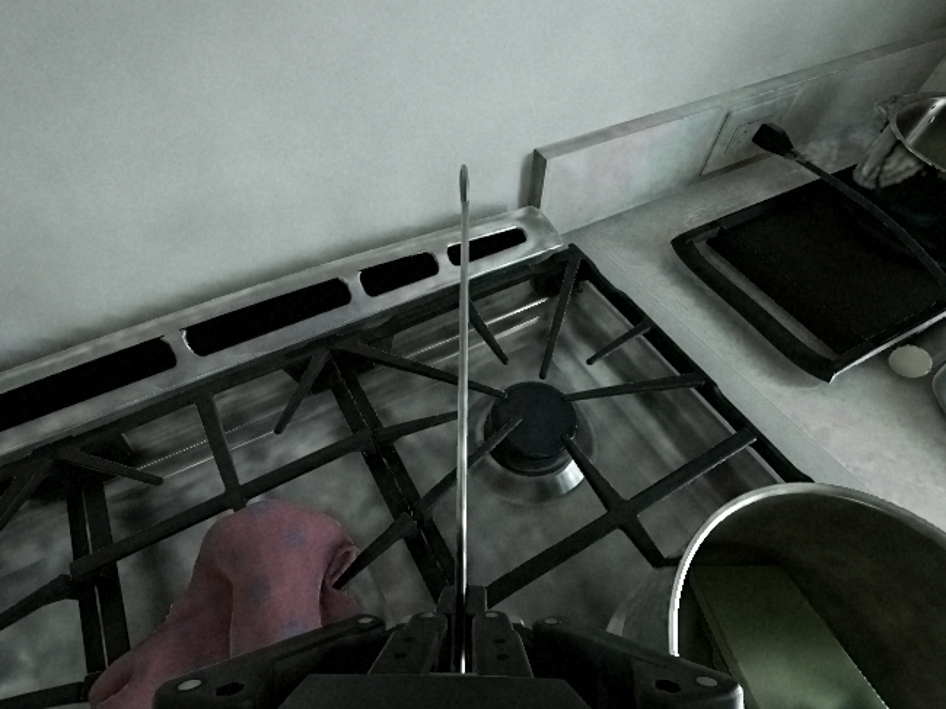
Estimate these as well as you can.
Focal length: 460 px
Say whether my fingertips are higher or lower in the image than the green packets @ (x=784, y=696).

higher

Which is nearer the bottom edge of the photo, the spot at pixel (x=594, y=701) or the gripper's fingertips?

the spot at pixel (x=594, y=701)

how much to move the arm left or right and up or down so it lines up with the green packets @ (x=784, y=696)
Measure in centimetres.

15.2 centimeters right / 5.3 centimeters down

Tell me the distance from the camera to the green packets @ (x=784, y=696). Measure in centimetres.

21.9 centimeters

